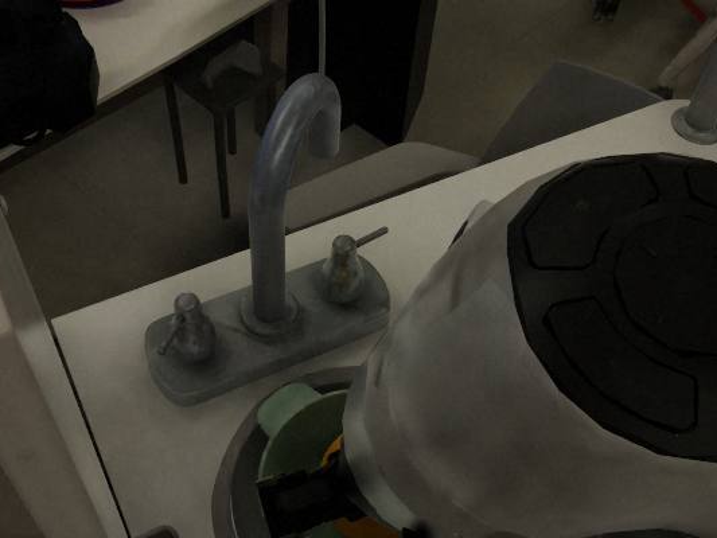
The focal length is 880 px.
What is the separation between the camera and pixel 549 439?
6.79 inches

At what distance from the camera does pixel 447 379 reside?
0.20m

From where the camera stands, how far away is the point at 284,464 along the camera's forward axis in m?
0.53

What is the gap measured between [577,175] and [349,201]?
30.22 inches

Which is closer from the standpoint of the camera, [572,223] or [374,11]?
[572,223]

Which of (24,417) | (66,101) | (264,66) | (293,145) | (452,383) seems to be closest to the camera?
(24,417)

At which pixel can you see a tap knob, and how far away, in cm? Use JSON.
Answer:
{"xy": [342, 283], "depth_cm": 53.7}

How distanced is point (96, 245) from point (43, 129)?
0.76m

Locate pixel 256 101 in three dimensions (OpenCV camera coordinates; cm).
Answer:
(-21.4, -35.1, 183.9)

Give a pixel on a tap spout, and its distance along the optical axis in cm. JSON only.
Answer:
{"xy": [308, 105], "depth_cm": 45.3}

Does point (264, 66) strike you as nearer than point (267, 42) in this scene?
Yes

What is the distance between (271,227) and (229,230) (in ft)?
4.28

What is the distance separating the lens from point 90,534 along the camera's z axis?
153mm

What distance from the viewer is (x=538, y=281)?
0.565ft

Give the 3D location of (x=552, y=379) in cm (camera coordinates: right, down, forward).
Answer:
(3.7, 2.1, 16.7)

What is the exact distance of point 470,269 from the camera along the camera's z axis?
0.19m

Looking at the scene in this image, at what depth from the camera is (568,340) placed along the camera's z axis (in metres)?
0.17

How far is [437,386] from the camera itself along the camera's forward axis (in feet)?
0.67

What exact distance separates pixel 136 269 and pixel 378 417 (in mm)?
1470
